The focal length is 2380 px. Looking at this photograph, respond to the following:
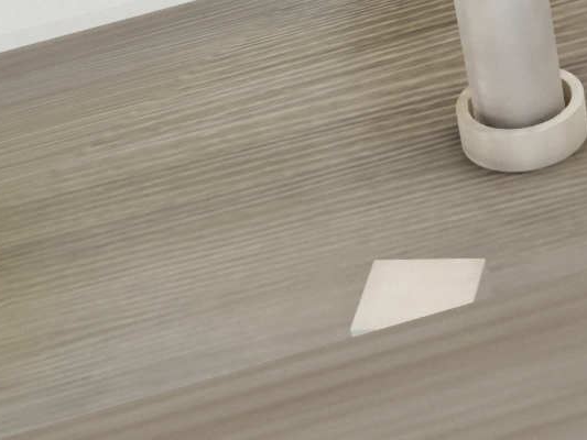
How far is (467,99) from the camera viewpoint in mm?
756

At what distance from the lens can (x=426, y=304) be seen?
60.3 centimetres

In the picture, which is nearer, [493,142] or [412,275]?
[412,275]

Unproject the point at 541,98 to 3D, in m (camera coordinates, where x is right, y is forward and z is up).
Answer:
(0.077, 0.737, 0.038)

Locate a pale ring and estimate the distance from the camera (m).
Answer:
(501, 156), 0.740 m

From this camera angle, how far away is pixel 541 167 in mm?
741

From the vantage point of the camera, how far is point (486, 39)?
72.4 centimetres

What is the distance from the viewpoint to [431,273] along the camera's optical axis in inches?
24.13

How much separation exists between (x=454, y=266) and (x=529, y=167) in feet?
0.440

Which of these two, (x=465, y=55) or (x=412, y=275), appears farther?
(x=465, y=55)

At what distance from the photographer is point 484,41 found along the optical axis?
72.5cm

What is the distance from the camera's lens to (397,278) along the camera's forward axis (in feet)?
2.014

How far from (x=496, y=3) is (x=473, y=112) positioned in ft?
0.178

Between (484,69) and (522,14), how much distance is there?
23 millimetres

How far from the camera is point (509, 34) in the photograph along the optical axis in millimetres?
721

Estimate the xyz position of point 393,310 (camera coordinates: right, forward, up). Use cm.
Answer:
(2.5, 60.3, -2.3)

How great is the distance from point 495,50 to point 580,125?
4.1 cm

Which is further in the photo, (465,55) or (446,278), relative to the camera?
(465,55)
